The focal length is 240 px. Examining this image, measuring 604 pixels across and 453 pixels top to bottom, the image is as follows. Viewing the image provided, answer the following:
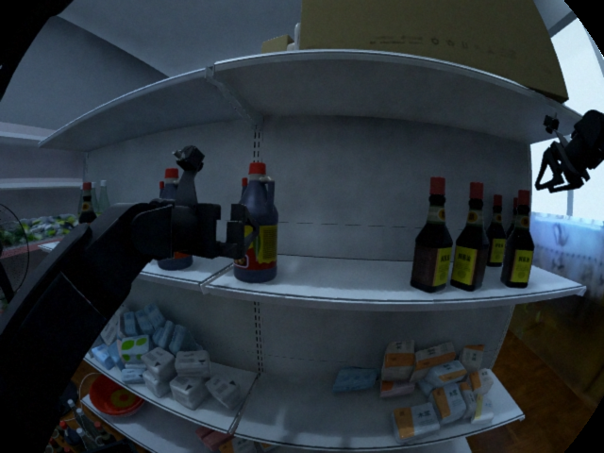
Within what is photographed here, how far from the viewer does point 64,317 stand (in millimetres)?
112

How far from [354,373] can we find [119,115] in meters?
1.05

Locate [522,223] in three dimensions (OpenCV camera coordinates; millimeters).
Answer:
(461, -7, 349)

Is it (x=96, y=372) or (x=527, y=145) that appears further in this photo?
(x=96, y=372)

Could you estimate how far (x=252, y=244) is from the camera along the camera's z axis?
1.329 ft

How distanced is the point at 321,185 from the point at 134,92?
0.53m

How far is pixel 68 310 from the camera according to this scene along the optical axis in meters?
0.12

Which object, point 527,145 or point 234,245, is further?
point 527,145

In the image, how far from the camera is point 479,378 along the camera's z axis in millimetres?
517

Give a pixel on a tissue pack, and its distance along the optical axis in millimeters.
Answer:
(147, 328), 656 millimeters

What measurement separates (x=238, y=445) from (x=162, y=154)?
3.612ft

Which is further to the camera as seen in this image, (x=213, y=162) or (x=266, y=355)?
(x=266, y=355)

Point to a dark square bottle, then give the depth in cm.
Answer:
(434,253), 36.6 cm

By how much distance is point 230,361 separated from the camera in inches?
29.52

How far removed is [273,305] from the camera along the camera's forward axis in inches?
27.27

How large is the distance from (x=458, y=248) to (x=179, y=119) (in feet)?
2.54

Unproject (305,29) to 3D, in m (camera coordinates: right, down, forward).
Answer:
(0.007, -0.437, 0.404)

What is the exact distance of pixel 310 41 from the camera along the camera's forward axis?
15.93 inches

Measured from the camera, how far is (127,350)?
1.855 ft
